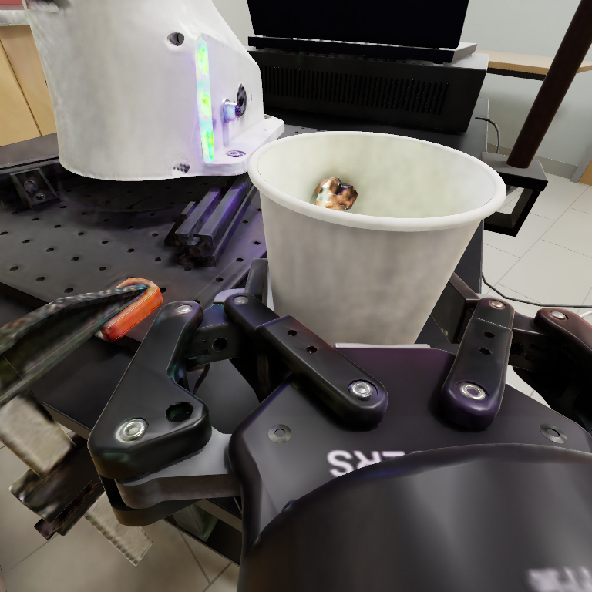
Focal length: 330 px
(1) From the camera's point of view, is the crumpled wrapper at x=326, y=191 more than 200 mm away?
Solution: no
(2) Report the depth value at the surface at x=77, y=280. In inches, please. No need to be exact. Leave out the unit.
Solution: 8
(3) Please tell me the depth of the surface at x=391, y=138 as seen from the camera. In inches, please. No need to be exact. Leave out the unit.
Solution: 6
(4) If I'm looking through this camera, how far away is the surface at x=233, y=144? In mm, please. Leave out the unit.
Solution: 289
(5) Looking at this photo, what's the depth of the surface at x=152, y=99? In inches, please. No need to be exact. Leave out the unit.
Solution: 9
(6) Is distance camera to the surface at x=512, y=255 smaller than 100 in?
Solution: yes
